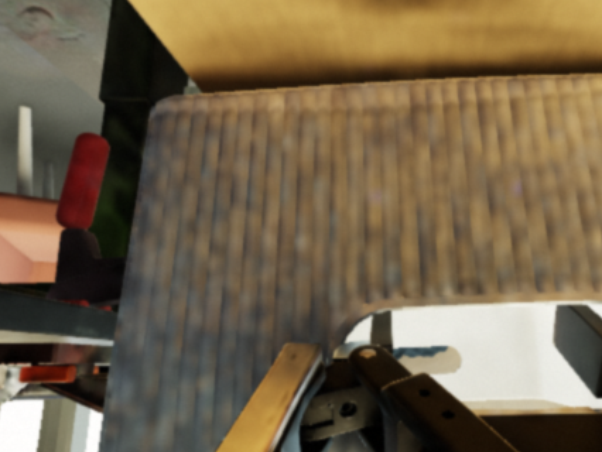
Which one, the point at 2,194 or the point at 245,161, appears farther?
the point at 2,194

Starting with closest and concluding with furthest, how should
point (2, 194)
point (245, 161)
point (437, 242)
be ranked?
point (437, 242) → point (245, 161) → point (2, 194)

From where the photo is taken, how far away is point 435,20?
14.6 centimetres

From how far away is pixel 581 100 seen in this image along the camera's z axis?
0.147m

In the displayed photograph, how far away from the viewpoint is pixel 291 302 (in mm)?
145

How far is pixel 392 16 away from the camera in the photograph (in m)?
0.147

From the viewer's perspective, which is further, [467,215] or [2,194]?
[2,194]

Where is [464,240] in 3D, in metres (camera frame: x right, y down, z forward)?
(0.058, 0.006, 0.137)

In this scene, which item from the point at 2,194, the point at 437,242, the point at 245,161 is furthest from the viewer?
the point at 2,194

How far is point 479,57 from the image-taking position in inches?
6.23

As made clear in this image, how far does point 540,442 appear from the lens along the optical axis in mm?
72

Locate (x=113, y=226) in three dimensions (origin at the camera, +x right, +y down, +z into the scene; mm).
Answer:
(-168, 6, 434)

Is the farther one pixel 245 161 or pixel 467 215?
pixel 245 161

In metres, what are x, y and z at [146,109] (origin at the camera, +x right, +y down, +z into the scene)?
(-0.146, -0.111, 0.475)

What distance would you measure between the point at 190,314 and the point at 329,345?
0.166 ft

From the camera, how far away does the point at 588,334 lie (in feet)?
0.380

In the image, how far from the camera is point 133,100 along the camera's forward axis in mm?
477

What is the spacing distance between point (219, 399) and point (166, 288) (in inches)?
1.75

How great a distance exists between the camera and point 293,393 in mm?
94

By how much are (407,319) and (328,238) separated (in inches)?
14.51

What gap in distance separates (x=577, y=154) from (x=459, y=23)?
6.3 centimetres

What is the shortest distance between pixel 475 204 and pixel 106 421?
0.488 ft

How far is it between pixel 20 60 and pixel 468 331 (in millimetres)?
1462
